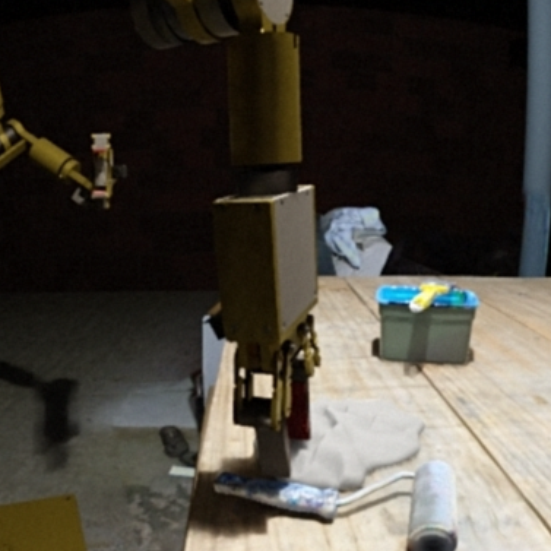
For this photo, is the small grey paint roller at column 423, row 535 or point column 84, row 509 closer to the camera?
The small grey paint roller at column 423, row 535 is closest.
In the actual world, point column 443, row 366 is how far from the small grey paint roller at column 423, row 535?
Around 0.42 m, point to point.
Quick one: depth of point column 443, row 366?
Somewhere near 0.69 m.
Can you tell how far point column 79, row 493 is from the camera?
Around 1.54 m.
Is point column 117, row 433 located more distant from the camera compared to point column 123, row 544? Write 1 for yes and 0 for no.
1
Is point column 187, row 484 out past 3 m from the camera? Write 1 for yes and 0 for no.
0
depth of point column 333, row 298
Approximately 1.12 m.
